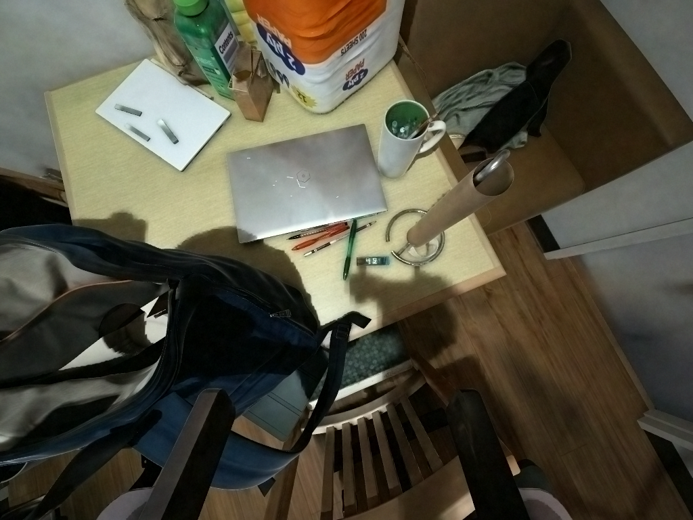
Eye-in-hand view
**How far does point <593, 227> lie from the point of view of this shot, in m? Return JSON.**
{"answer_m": 1.02}

**In this picture, how far from the camera is the wooden chair @ <380, 345>, in m? Return JSON.**
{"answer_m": 0.80}

**what depth is point <596, 22> at
Measure in m. Return JSON.**
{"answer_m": 0.74}

**Camera distance of the brown cardboard tube @ <464, 196>, in m? Return JSON.**
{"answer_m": 0.28}

**Which has the larger distance to the camera, the white rectangular slab @ <168, 125> or the dark cloth @ <503, 115>? Return JSON.**
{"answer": "dark cloth"}

**How much distance separates the camera from the small brown carton @ <246, 95>, in m? Return JSON.**
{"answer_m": 0.52}

